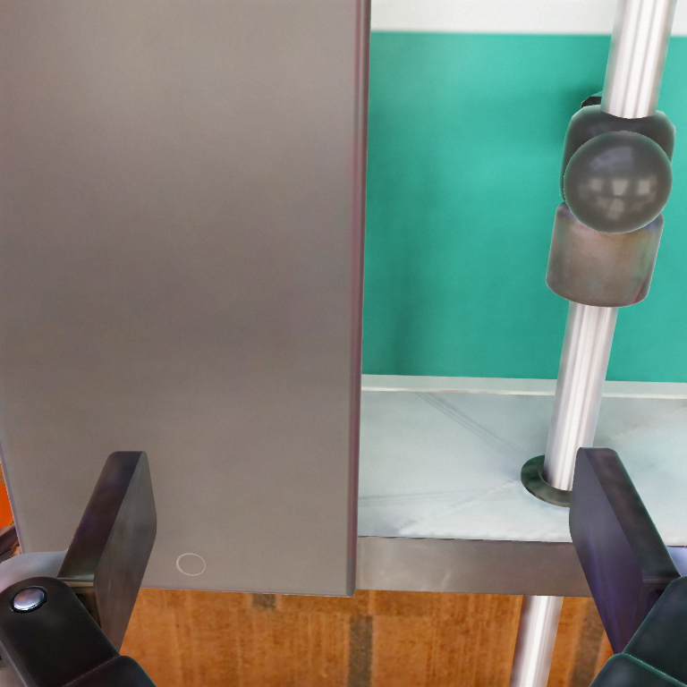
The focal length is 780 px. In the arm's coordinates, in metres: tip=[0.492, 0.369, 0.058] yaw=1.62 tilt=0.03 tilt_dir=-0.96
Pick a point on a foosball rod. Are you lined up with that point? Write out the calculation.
Foosball rod: pixel (601, 264)
Going straight down, the gripper lands at: (362, 328)
Error right in the picture ~ 0.072 m
Error up in the picture ~ 0.013 m
Picture right, in the arm's axes = (cos(yaw), sin(yaw)) = (cos(1.62), sin(1.62)) = (-0.049, 0.999)
Picture up, in the arm's axes = (-sin(yaw), cos(yaw)) = (-0.999, -0.049)
Move = error right * picture right + error up * picture up = 0.072 * (-0.049, 0.999) + 0.013 * (-0.999, -0.049) = (-0.017, 0.071) m
Goal = tip + move = (0.492, 0.369) + (-0.017, 0.071) = (0.475, 0.440) m
Distance to move = sqrt((-0.017)**2 + 0.071**2) = 0.073 m
Lined up (within 0.02 m)? 0.073 >= 0.02, so no
